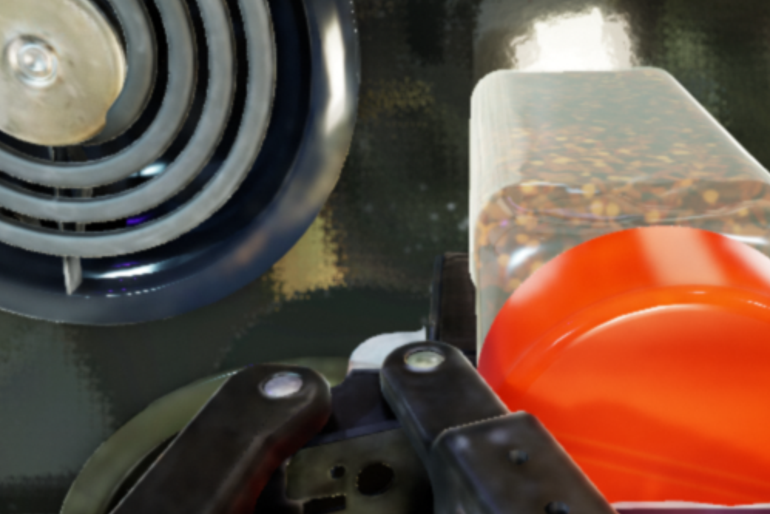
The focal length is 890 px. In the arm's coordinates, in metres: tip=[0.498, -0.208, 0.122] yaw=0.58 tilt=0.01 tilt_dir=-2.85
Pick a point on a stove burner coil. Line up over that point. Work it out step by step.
Stove burner coil: at (47, 39)
Spot straight below the gripper: (573, 151)
Gap right in the image ~ -0.154 m
Gap up in the image ~ 0.029 m
Image right, in the arm's axes = (cos(yaw), sin(yaw)) = (cos(0.58), sin(0.58)) = (0.836, 0.548)
Image up, in the arm's axes = (-sin(yaw), cos(yaw)) = (-0.548, 0.836)
Move = gap right * image right + gap up * image up = -0.154 * (0.836, 0.548) + 0.029 * (-0.548, 0.836) = (-0.145, -0.060) m
Goal = tip + move = (0.498, -0.208) + (-0.145, -0.060) = (0.353, -0.268) m
Length of the move = sqrt((-0.145)**2 + (-0.060)**2) = 0.157 m
Lined up to begin with (within 0.02 m)? 0.157 >= 0.02, so no
